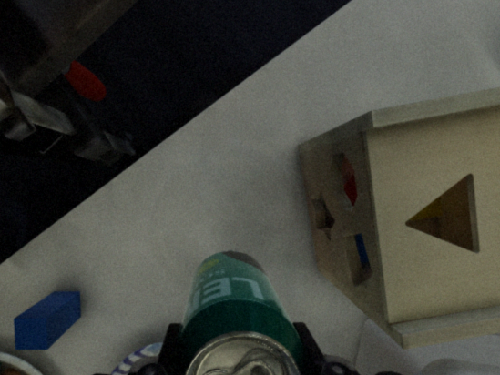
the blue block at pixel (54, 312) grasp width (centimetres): 4.0
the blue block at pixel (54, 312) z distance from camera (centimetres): 25.6
